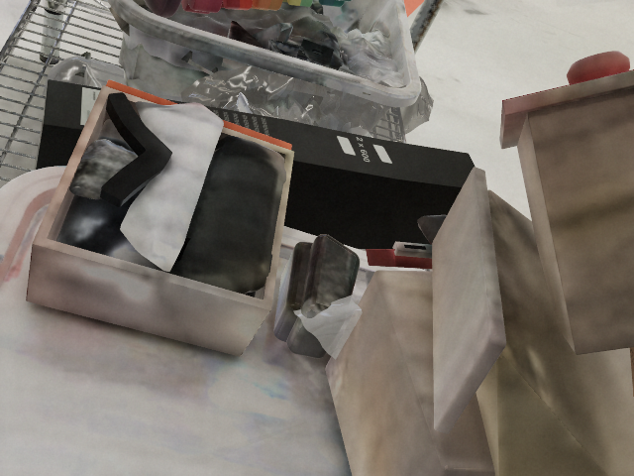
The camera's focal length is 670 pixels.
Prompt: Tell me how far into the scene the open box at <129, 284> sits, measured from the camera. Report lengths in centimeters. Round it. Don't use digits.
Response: thirty-seven centimetres

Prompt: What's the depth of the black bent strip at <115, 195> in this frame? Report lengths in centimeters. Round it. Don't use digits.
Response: thirty-eight centimetres

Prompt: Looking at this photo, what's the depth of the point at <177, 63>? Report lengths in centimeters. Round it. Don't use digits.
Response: seventy-five centimetres

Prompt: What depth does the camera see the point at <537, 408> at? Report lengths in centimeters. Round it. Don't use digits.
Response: twenty-eight centimetres

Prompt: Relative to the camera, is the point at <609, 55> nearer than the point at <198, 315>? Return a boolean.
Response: true

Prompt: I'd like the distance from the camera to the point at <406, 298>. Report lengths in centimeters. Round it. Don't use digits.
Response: thirty-eight centimetres

